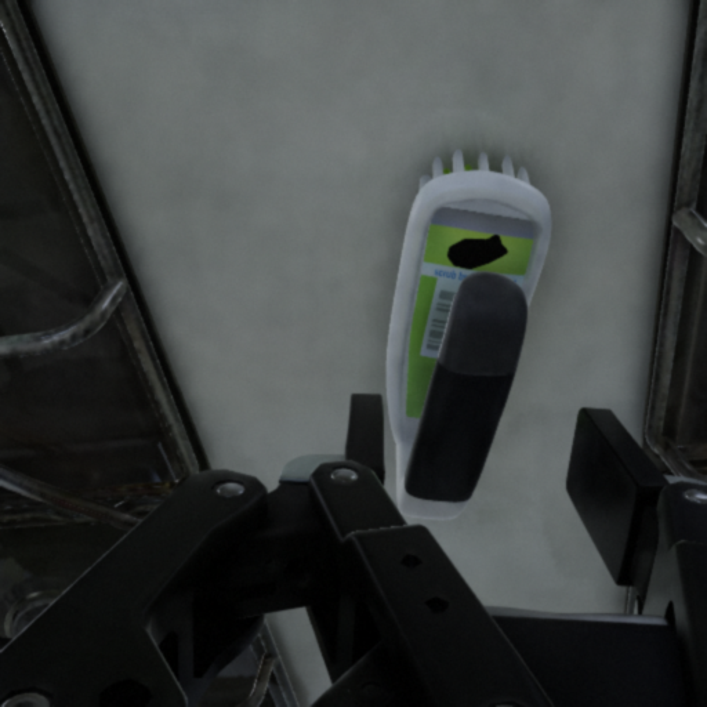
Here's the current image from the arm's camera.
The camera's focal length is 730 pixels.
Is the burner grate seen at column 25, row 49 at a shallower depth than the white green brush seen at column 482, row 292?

No.

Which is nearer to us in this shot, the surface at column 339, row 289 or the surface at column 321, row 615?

The surface at column 321, row 615.

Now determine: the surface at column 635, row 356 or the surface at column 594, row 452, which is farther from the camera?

The surface at column 635, row 356.

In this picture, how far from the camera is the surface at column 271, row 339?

~25.8 cm.

